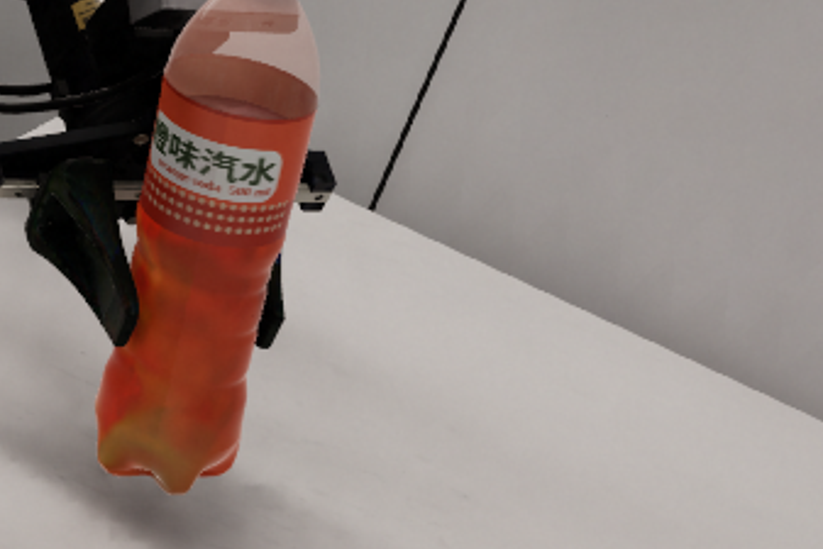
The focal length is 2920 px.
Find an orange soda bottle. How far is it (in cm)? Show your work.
Location: (172, 374)
Opposite edges: (137, 204), (285, 238)
Size in the image = sqrt((285 - 137)^2 + (238 - 204)^2) = 152 px
True size ≈ 6.1 cm
Depth = focal length * true size / size in the image = 2920 * 6.1 / 152 = 117.2 cm
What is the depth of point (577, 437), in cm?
158.1
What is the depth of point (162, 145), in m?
1.152
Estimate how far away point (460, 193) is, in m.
1.873
